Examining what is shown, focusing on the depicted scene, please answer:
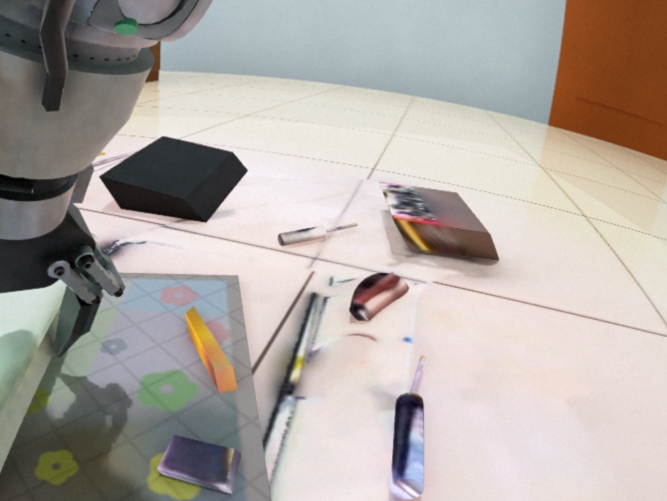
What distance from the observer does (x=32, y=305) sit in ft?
0.839

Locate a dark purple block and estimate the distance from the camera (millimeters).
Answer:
(179, 461), 214 millimeters

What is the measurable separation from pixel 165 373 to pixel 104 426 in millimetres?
59

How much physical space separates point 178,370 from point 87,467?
0.312ft

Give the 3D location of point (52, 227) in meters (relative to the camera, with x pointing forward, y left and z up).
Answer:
(0.158, 0.108, 0.010)

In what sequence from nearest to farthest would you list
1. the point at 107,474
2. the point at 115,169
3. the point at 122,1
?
the point at 122,1 < the point at 107,474 < the point at 115,169

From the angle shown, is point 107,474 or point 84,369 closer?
point 107,474

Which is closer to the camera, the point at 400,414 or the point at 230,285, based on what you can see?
the point at 400,414

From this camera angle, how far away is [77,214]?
0.640 feet

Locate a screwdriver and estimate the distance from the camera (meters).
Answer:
[412, 419], 0.256 meters

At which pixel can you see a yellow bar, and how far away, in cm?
(203, 343), 29.8 cm

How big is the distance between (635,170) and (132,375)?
6.092 ft

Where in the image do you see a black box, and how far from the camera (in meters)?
(164,180), 0.543 meters

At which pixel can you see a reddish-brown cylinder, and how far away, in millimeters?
(381, 288), 411 millimeters

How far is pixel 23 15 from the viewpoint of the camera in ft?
0.301

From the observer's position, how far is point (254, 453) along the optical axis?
23.3 centimetres

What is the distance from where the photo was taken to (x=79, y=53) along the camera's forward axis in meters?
0.110

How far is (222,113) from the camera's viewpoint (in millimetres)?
1276

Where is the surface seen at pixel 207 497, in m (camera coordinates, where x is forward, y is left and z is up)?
(0.201, 0.059, -0.121)

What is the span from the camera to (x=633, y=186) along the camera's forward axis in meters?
1.205

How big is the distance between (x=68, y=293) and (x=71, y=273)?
5.2 cm

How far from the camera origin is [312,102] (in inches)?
66.99
